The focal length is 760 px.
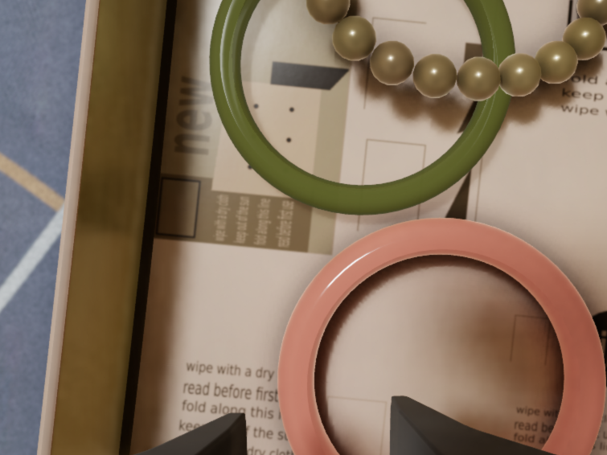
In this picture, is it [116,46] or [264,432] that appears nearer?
[116,46]

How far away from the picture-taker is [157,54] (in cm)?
18.5

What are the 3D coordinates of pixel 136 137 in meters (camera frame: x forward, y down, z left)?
(0.174, -0.020, 0.038)

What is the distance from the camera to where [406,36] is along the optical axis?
18.2cm

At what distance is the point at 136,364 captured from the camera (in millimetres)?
189

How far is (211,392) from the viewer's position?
0.18 meters

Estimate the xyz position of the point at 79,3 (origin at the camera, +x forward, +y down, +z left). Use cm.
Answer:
(19.2, -5.6, 5.6)

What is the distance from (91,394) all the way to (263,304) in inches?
1.76

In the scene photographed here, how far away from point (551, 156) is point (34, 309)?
133 mm

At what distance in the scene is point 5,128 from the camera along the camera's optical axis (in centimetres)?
19.3

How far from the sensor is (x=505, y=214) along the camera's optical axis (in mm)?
182

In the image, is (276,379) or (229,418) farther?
(276,379)

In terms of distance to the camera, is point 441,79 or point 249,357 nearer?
point 441,79

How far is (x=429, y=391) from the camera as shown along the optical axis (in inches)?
7.21

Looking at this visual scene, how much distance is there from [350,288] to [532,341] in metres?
0.05

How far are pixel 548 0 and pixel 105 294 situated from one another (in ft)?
0.41

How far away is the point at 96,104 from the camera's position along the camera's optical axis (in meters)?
0.15
